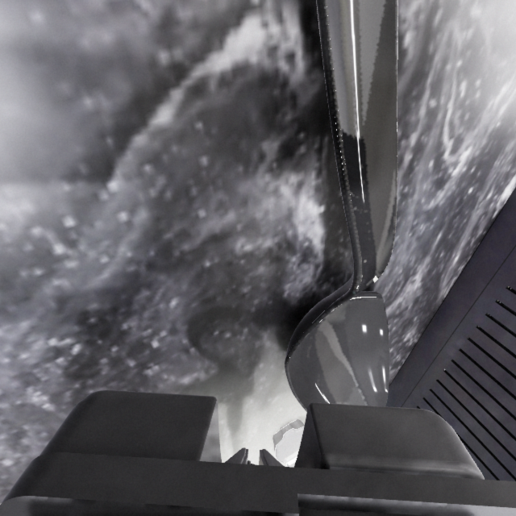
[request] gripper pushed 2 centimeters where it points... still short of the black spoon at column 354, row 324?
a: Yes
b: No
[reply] a
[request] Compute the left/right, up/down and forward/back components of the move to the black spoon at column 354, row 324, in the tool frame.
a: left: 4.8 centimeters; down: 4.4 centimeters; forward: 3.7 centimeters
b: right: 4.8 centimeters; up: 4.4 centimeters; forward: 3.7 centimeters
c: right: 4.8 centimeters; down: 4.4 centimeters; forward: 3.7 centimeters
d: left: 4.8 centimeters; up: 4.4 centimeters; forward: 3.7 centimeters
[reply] b
